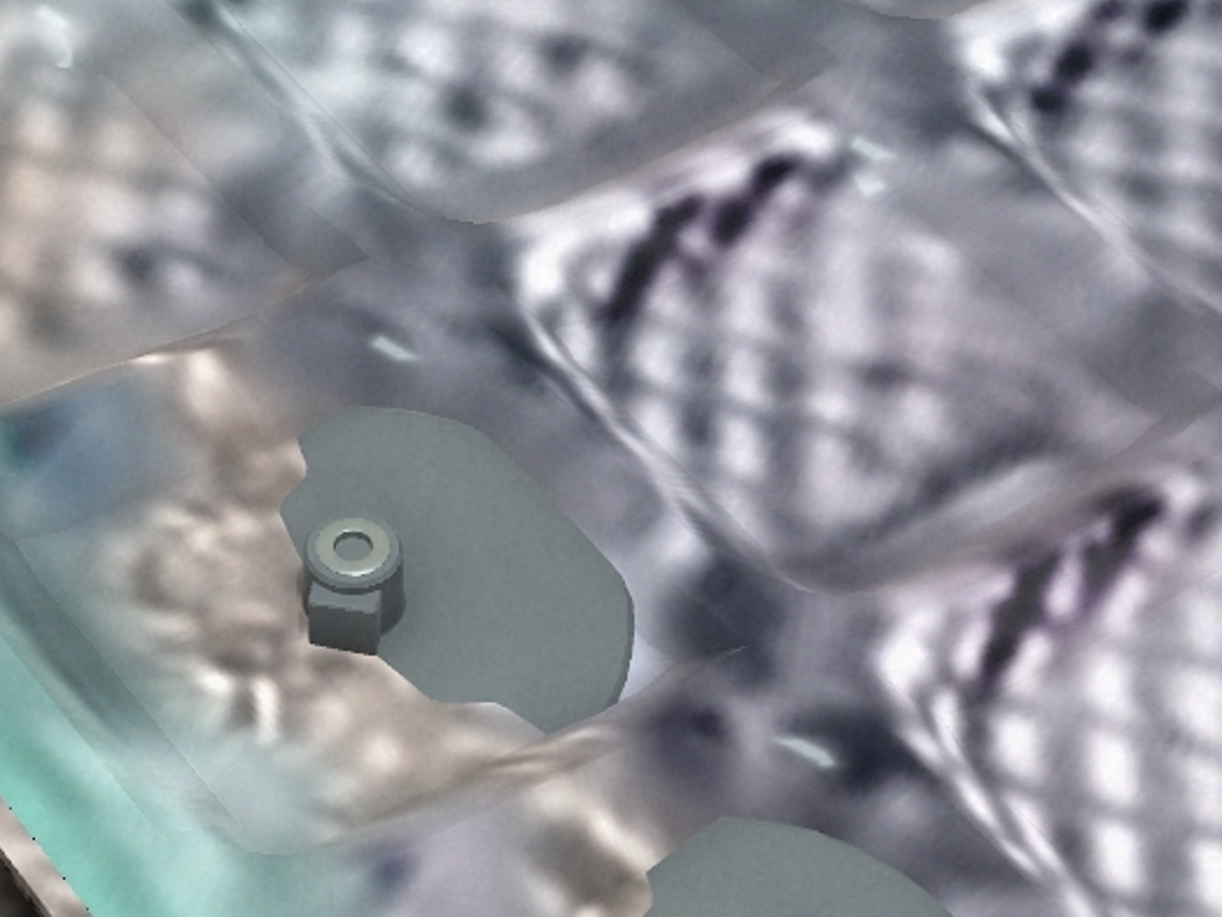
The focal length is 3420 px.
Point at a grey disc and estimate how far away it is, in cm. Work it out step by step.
Location: (479, 586)
Edges: (280, 511), (634, 617)
Size in pixels = sqrt((634 - 280)^2 + (617 - 511)^2) = 370 px
True size ≈ 4.3 cm
Depth = focal length * true size / size in pixels = 3420 * 4.3 / 370 = 39.7 cm
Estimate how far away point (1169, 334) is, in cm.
42.5
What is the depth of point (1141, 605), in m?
0.402
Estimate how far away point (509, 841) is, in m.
0.358
